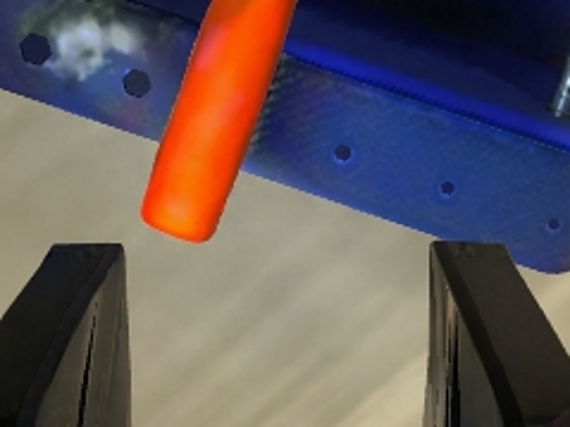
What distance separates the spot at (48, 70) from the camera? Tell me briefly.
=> About 0.288m from the camera.
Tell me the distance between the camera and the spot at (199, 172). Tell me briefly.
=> Maybe 0.247m.
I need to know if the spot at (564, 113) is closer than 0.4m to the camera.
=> Yes
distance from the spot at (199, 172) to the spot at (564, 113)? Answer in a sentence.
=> I'd say 0.090m.
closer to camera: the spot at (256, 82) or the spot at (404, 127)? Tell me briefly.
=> the spot at (256, 82)
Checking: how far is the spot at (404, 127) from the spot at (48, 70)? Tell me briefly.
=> 0.071m
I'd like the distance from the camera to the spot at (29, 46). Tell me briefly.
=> About 0.336m from the camera.
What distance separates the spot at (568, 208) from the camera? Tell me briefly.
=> 0.281m from the camera.
